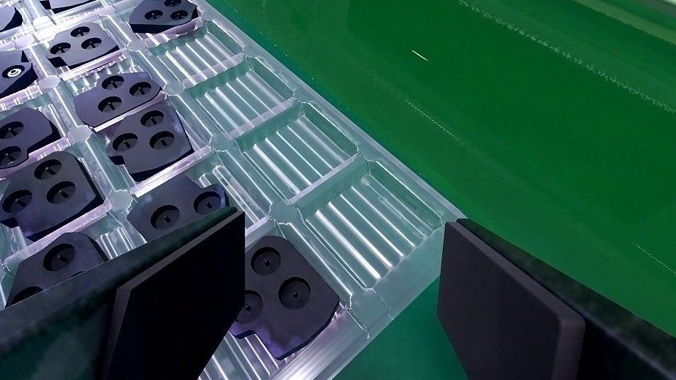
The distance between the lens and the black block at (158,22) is 24.3 cm.
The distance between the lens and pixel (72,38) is 23.3 cm.
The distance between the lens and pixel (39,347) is 3.4 cm.
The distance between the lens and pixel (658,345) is 3.6 cm.
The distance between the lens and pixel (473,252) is 7.2 cm.
